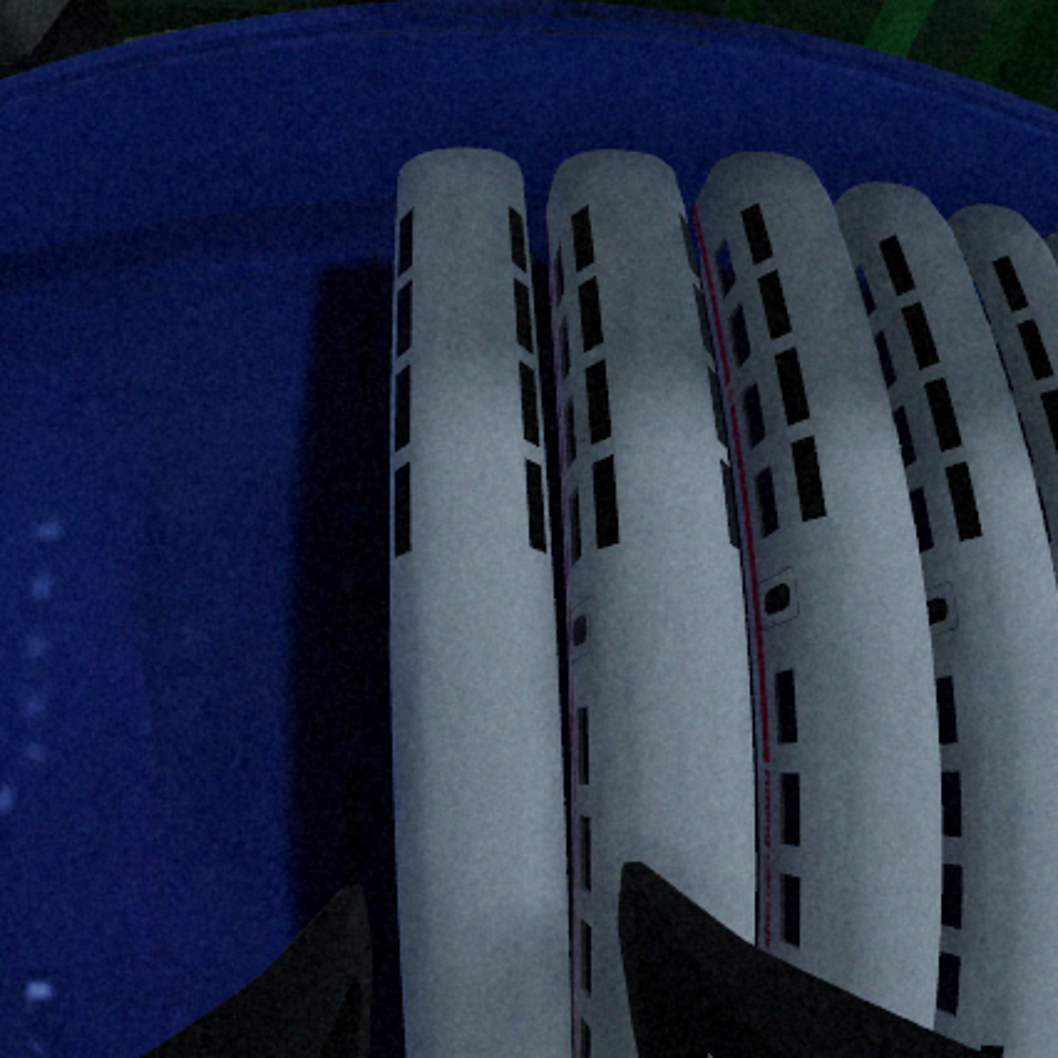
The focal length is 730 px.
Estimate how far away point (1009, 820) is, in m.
0.123
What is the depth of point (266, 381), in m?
0.179
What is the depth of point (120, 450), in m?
0.175
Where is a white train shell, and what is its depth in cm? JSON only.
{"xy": [480, 979], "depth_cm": 11.4}
